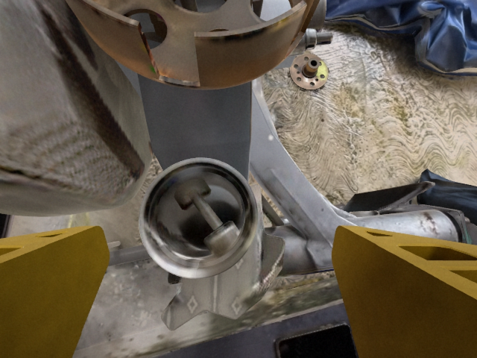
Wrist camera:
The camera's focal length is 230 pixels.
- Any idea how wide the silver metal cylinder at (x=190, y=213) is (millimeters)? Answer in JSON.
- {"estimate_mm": 55}
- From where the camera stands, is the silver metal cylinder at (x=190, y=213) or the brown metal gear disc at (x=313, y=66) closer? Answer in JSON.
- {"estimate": "silver metal cylinder"}
